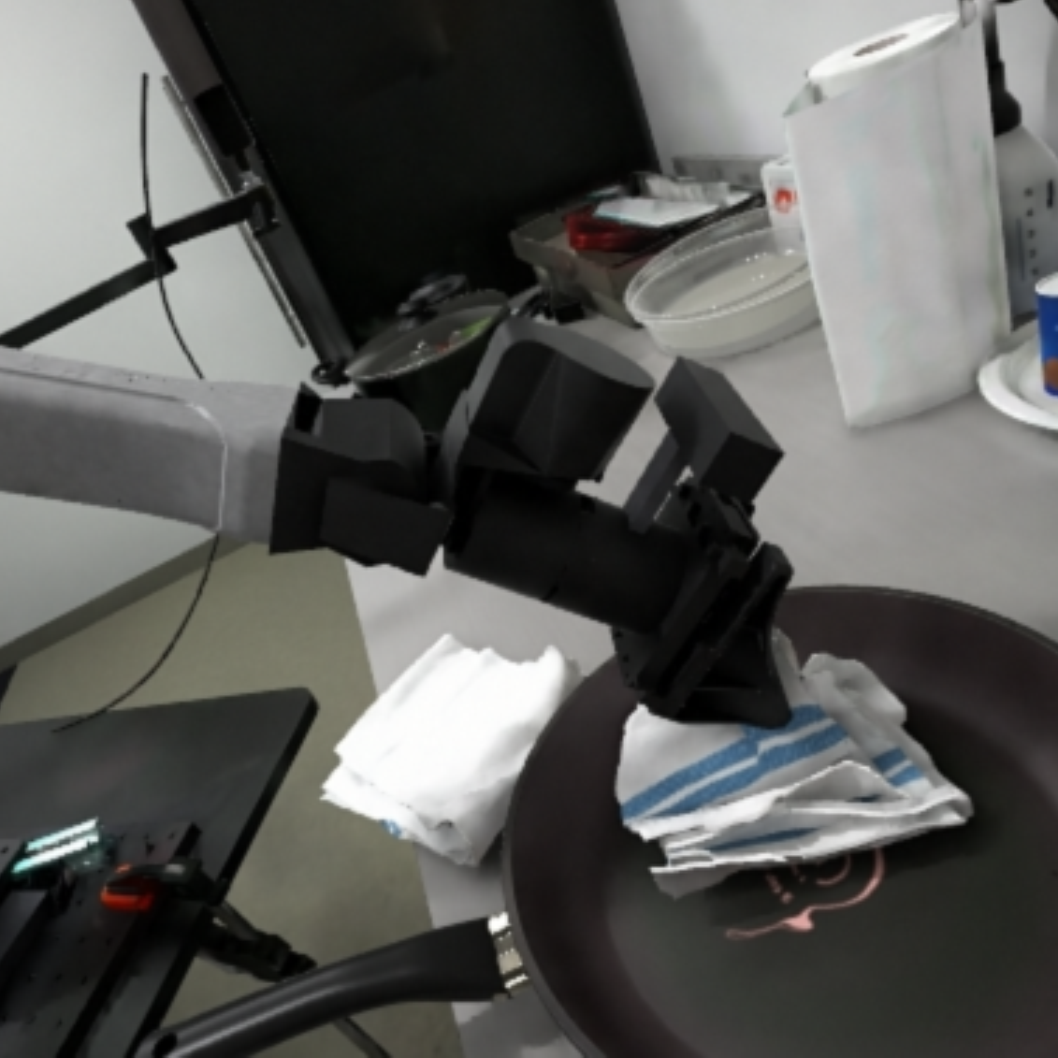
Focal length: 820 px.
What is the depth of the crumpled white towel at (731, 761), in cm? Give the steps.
Real size ≈ 16.6 cm
Edges: (617, 792), (905, 715)
Size in the image = √((905 − 617)² + (792 − 715)²) = 298 px
Depth = focal length × real size ÷ size in the image = 820 × 16.6 ÷ 298 = 45.7 cm
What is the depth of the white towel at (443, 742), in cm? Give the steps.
Real size ≈ 15.5 cm
Edges: (392, 835), (493, 653)
Size in the image = √((493 − 392)² + (835 − 653)²) = 208 px
Depth = focal length × real size ÷ size in the image = 820 × 15.5 ÷ 208 = 61.1 cm
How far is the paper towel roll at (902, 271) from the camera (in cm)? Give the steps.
Real size ≈ 31.9 cm
Edges: (878, 34), (917, 412)
Size in the image = √((917 − 878)² + (412 − 34)²) = 380 px
Depth = focal length × real size ÷ size in the image = 820 × 31.9 ÷ 380 = 68.8 cm
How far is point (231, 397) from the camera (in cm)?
35.8
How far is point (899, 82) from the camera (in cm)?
60.1
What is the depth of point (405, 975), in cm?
40.0
